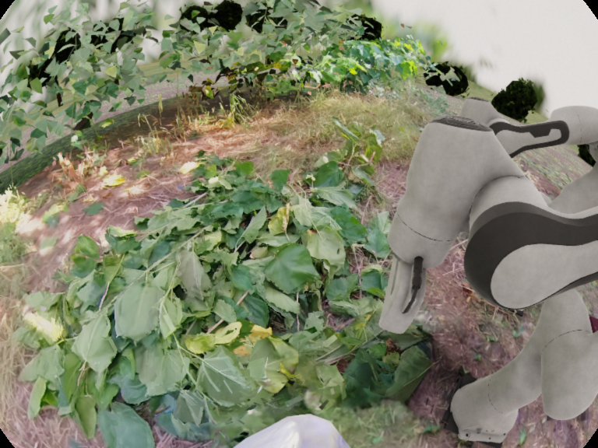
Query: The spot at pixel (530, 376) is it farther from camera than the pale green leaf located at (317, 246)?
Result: no
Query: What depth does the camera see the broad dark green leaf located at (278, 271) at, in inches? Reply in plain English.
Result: The broad dark green leaf located at (278, 271) has a depth from the camera of 26.4 in.
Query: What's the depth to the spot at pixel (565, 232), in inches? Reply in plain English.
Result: From the lens, the spot at pixel (565, 232) is about 4.2 in away.
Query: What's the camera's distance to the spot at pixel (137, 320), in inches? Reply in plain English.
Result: Relative to the camera, the spot at pixel (137, 320) sits at a depth of 17.9 in.
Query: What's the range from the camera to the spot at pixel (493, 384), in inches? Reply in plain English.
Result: The distance from the camera to the spot at pixel (493, 384) comes out to 13.0 in.
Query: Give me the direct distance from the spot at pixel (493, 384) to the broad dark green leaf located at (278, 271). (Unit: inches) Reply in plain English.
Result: The real-world distance between the spot at pixel (493, 384) and the broad dark green leaf located at (278, 271) is approximately 24.0 in.
